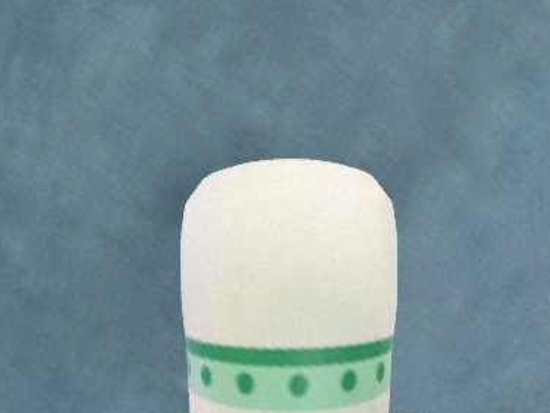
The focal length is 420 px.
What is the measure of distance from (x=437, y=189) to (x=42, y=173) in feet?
0.462

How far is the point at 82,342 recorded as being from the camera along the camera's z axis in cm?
14.8

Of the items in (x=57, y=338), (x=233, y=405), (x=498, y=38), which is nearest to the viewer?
(x=233, y=405)

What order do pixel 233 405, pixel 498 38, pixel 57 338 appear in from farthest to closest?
pixel 57 338
pixel 498 38
pixel 233 405

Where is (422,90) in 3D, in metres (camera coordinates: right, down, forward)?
(0.049, -0.039, 0.130)

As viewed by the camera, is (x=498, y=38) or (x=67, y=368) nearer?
(x=498, y=38)

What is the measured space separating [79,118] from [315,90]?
0.269 ft

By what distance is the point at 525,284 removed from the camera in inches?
5.54

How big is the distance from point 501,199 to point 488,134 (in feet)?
0.079

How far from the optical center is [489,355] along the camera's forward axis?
0.146m

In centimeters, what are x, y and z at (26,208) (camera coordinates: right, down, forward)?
(-9.4, 0.1, 14.0)

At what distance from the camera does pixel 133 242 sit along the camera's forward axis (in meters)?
0.141

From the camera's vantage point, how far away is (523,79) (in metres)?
0.128

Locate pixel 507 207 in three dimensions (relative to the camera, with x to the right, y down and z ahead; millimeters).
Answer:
(84, 0, 136)

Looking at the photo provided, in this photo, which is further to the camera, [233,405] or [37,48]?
[37,48]

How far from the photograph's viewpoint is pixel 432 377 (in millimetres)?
148

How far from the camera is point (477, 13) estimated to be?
125 millimetres

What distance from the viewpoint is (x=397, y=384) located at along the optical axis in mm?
148

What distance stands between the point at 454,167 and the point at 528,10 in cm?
6.8

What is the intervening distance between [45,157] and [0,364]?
0.327 ft

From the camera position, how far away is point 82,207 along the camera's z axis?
13.9cm

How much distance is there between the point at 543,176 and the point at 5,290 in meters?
0.217
